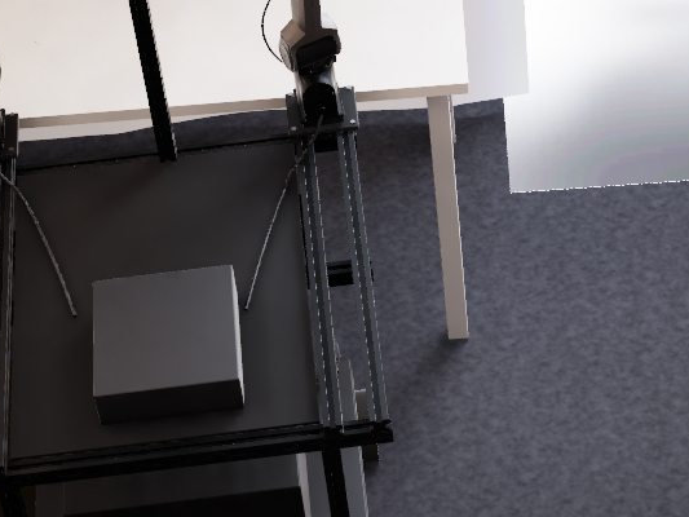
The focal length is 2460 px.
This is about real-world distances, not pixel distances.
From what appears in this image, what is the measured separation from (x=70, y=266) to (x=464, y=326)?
3.413ft

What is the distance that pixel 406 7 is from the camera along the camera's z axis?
454.3 cm

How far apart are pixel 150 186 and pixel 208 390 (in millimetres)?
559

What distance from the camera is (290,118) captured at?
4326 millimetres

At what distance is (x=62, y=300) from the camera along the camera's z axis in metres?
4.10

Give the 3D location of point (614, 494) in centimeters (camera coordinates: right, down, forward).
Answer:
(50.7, 44.3, 461.0)

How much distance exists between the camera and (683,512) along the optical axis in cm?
456.4

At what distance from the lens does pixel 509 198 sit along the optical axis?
5.22m

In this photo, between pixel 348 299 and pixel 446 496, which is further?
pixel 348 299

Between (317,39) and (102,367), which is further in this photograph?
(317,39)

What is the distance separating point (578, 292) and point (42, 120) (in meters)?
1.21

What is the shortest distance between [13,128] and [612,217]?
54.87 inches

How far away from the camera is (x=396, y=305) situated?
501.9 cm

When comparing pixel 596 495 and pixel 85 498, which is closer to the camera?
pixel 85 498

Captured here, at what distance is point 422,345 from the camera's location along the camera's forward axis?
493.1 cm

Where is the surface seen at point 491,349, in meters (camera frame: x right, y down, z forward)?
(0.294, 0.182, 4.906)

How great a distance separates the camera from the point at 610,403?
4.77 metres
